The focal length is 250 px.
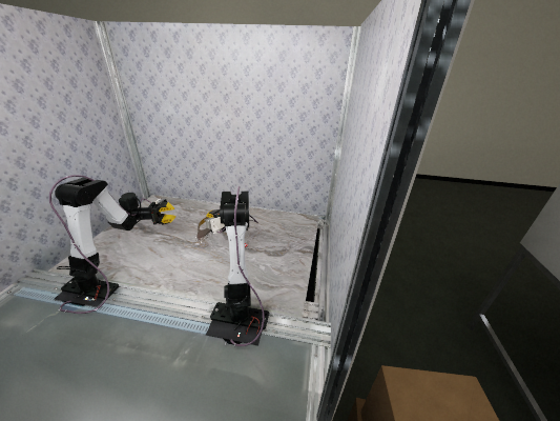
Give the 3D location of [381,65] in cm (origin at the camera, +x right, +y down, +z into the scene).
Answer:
(21.6, -30.7, 52.7)

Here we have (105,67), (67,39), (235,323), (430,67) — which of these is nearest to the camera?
(430,67)

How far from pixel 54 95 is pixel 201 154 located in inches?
25.94

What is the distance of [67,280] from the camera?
998 millimetres

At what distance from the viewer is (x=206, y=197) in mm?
1602

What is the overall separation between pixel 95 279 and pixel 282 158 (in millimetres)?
1006

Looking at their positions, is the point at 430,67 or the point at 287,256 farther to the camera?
the point at 287,256

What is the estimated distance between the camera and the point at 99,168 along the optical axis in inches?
51.02

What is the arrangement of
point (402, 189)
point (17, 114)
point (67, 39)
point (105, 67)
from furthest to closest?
point (105, 67), point (67, 39), point (17, 114), point (402, 189)

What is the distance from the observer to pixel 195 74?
1.240m

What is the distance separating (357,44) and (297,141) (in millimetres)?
489

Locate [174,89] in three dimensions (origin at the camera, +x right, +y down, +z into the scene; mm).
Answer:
(-551, -631, 1297)

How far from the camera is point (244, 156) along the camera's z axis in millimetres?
1415

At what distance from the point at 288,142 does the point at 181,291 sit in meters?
0.882

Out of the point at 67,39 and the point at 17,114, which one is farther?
the point at 67,39

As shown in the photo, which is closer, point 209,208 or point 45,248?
point 45,248

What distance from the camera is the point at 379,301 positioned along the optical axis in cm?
191.8

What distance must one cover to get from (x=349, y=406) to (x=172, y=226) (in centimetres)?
134.7

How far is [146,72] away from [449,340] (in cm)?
244.5

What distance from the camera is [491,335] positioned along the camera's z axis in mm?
1525

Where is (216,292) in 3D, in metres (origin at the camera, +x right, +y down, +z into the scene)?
(-0.247, 0.319, 0.972)

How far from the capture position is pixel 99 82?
1241 mm

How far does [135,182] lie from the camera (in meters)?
1.564
